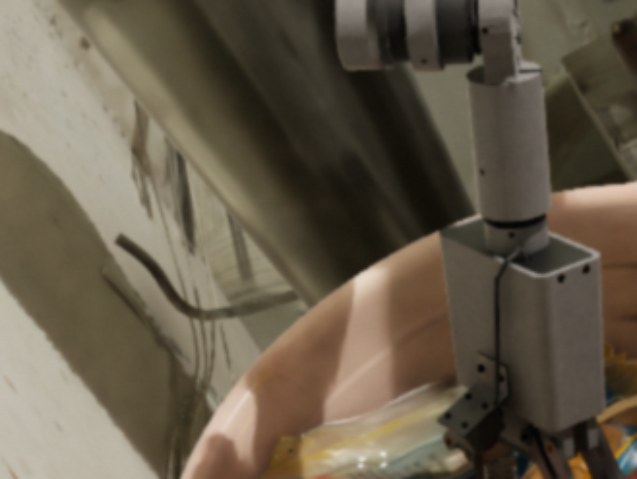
Could you check which is nearer to the camera, the spot at (403, 460) or the spot at (498, 175)?
I'd say the spot at (498, 175).
The spot at (374, 146) or the spot at (382, 447): which one is nearer the camera?
It's the spot at (382, 447).
How far does the camera sit from the spot at (291, 241)?
It's 2.09 m away.
Depth estimate for the spot at (512, 51), please.
1.07 m.
In three-dimensional space, how far apart are the spot at (498, 175) and the spot at (374, 146)?
I'd say 0.94 m.
distance camera the spot at (417, 460)
Around 1.27 m.
